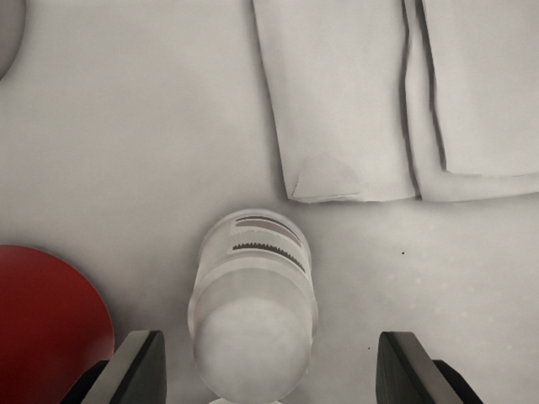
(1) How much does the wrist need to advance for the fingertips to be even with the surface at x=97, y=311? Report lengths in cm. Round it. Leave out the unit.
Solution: 5
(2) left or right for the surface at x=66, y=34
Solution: left
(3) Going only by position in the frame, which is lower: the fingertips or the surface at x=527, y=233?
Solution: The fingertips
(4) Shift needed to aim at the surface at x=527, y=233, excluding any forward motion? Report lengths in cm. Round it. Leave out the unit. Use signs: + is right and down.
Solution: [+11, -1]
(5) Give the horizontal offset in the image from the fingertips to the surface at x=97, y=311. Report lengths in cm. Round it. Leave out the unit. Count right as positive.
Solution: -7
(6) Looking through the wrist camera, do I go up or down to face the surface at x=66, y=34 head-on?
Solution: up
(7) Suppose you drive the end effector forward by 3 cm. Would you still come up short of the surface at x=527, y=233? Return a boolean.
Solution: True
